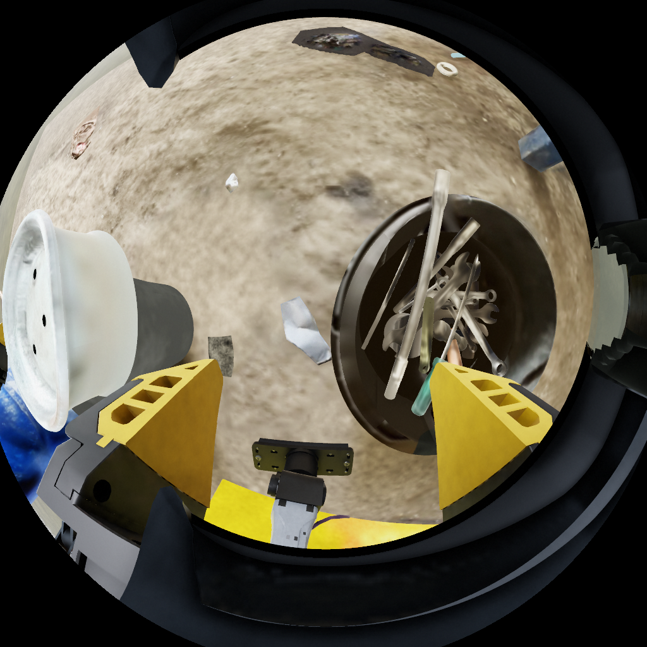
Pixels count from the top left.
Is the long steel socket bar at (441, 195) in excess of 6 inches from the lens? (yes/no) yes
does the white metal wheel hub at (59, 311) sit further than 8 inches away from the lens
(yes/no) no
Estimate depth: the silver ring spanner at (482, 341). A rough figure will do. Say it as you would aloud. twelve inches
Is the olive-yellow flat bar at (424, 347) at less than 19 inches from the camera? (yes/no) yes
Distance, the olive-yellow flat bar at (424, 347) to the silver ring spanner at (482, 341)? A rough figure will do. Say it as you would aloud. four inches
Which lies at a shorter distance from the camera: the spot at (101, 263) or the spot at (382, 295)? the spot at (101, 263)
Give me the range from the camera to the spot at (319, 484). A rough figure will do. Say it as you would aloud. twelve inches
